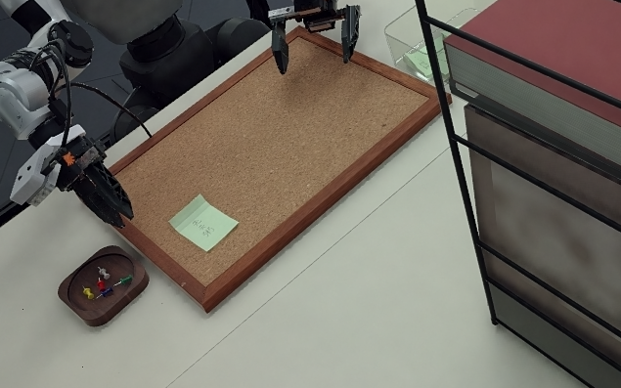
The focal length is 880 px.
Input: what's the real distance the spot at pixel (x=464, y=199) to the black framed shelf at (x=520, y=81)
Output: About 18.5 centimetres
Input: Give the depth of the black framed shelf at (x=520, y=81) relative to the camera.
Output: About 55.8 centimetres
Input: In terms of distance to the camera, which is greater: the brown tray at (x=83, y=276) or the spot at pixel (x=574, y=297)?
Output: The brown tray at (x=83, y=276)
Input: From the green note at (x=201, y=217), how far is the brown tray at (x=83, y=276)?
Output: About 15.5 centimetres
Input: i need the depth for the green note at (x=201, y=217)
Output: About 105.3 centimetres
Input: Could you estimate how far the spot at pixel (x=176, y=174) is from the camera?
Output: About 112.3 centimetres
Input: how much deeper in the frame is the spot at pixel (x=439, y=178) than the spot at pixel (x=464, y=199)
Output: About 28.2 centimetres
